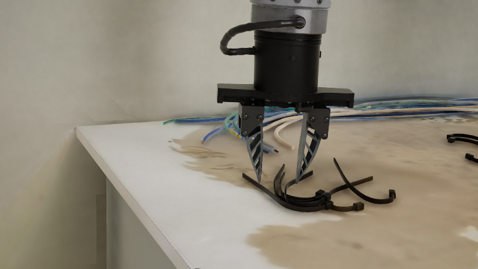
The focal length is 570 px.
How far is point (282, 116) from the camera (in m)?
0.93
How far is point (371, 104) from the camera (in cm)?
105.8
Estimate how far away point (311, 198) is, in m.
0.60
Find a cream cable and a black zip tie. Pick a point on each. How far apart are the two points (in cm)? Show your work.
Cream cable: pixel (442, 109), depth ≈ 105.8 cm
Black zip tie: pixel (360, 207), depth ≈ 59.0 cm
Gap in the image plane ≈ 28.2 cm
Depth gap = 105.8 − 59.0 = 46.8 cm
Distance = √(gap in the image plane² + depth gap²) = √(28.2² + 46.8²) = 54.6 cm
